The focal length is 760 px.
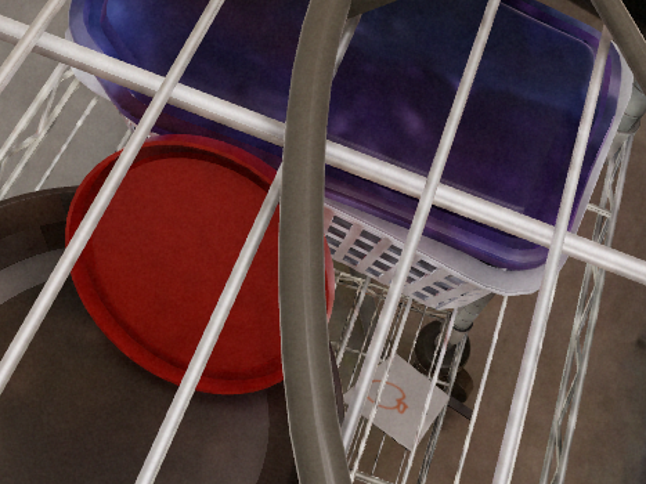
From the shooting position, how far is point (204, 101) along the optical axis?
168mm

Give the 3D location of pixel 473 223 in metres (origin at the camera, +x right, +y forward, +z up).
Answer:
(0.076, 0.379, 0.009)

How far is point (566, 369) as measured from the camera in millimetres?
503

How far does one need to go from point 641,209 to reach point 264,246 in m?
1.157

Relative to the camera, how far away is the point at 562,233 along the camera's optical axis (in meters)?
0.160

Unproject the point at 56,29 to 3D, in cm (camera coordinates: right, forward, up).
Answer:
(-25.6, 76.9, 20.4)

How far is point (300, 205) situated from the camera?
13.8cm

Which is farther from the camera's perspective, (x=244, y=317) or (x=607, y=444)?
(x=607, y=444)

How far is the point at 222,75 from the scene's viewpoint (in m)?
0.388

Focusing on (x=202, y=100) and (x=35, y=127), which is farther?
(x=35, y=127)

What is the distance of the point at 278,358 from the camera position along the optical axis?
41.4cm

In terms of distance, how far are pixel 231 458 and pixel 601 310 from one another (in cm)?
99.2

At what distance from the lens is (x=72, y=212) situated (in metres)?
0.400

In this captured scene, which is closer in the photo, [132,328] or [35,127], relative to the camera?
[132,328]

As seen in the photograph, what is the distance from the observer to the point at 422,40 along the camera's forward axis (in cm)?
41.4

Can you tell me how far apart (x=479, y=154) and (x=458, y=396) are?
0.786 metres

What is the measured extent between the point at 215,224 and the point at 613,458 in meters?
0.984

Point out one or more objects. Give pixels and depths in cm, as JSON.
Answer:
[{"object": "wire rack", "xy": [439, 365], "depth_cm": 46.6}, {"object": "white basket", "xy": [508, 281], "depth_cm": 37.0}]
